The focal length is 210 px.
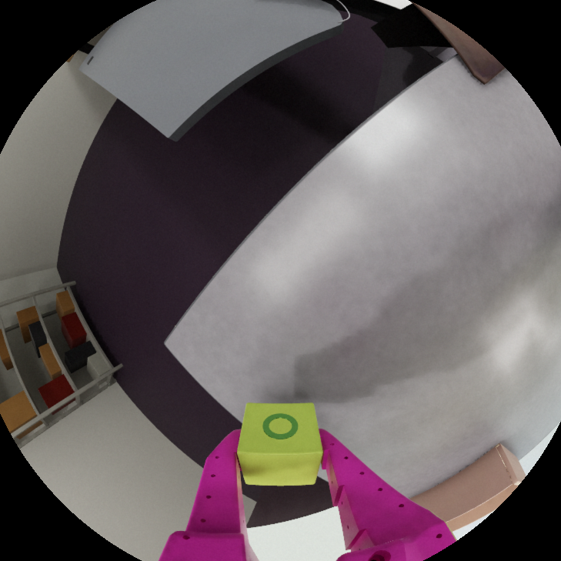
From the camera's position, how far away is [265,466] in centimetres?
5.9

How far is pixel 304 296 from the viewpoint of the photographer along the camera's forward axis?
103mm

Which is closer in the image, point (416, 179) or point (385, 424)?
point (416, 179)

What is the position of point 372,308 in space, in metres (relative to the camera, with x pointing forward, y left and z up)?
(0.095, -0.044, -0.013)

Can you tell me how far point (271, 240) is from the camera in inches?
4.01

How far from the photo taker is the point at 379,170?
3.22 inches

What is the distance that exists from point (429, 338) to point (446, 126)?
112mm

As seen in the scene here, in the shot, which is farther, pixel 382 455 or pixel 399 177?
pixel 382 455

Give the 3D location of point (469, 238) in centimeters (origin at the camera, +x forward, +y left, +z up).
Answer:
(7.5, -9.2, 2.1)

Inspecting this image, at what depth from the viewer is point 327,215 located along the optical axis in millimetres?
93

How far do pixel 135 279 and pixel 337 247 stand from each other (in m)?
1.408

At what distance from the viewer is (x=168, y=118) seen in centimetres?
22.8

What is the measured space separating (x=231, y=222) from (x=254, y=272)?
856 millimetres

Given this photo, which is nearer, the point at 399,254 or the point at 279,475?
the point at 279,475

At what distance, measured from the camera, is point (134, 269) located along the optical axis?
113.0 centimetres

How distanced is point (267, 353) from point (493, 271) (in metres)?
0.135

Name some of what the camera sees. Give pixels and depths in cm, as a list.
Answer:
- green cube (295, 455): 5.8 cm

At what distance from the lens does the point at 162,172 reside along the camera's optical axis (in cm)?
95.0
